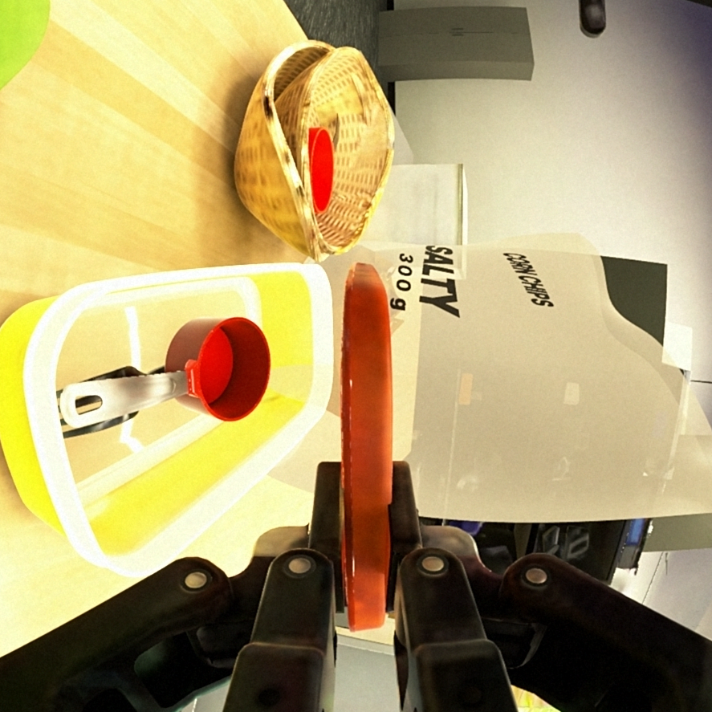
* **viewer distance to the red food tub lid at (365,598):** 9.8 cm.
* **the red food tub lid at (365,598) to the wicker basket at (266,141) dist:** 25.2 cm.
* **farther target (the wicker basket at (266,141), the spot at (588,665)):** The wicker basket at (266,141).
